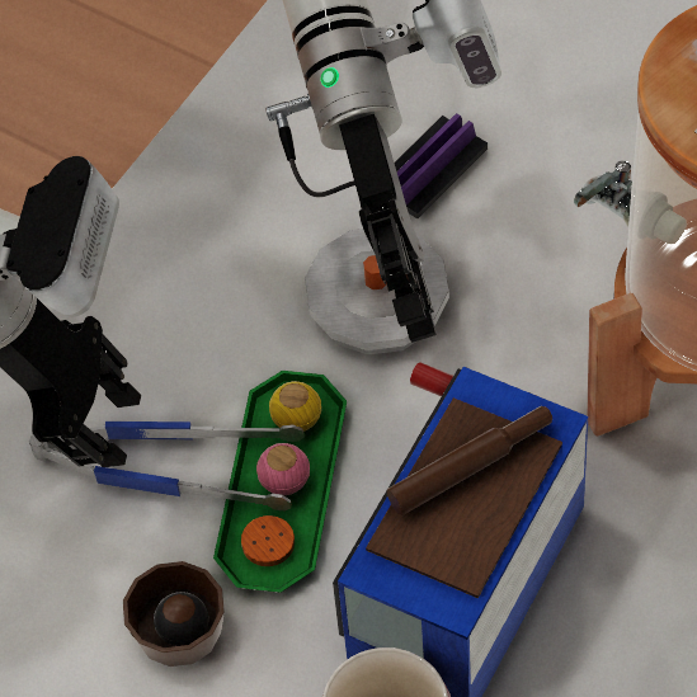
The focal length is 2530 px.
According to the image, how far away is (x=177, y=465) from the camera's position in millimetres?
1767

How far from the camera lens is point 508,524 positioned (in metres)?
1.59

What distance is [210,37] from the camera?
9.720ft

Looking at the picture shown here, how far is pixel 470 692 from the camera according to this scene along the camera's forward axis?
5.303ft

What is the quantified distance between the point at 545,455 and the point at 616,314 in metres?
0.11

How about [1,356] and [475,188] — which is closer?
[1,356]

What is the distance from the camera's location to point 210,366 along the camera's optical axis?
181.2 centimetres

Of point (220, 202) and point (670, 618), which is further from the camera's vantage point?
point (220, 202)

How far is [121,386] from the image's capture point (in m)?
1.72

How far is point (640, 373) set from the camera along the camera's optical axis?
1715mm

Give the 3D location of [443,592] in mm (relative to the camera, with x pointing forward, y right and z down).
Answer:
(1568, 59, 151)

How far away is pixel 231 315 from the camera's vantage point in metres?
1.84

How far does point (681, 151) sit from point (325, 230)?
17.21 inches

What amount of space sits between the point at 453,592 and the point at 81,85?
148.5 centimetres

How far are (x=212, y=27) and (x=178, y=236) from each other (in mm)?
1132

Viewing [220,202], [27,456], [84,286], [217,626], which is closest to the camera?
[84,286]

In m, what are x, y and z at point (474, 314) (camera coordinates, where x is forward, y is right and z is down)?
(1.825, 0.091, -0.025)

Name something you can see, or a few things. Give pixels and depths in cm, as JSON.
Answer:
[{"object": "holder", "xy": [439, 140], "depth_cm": 189.2}, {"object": "case", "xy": [408, 617], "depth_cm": 156.9}]
